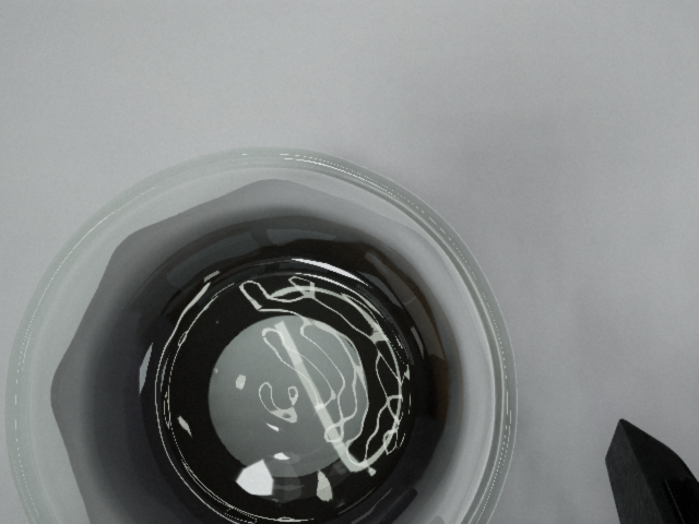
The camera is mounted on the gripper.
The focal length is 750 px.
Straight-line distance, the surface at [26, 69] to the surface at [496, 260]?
Estimated: 11.7 cm.
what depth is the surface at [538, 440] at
15.9 cm, roughly.
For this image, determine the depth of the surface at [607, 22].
17.7 cm from the camera.
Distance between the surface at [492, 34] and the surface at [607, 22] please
That's roughly 2.8 cm.
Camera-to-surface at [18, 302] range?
16.4 cm.
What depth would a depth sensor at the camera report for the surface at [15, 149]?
The depth is 17.0 cm.
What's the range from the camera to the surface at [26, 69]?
Somewhere near 17.4 cm.
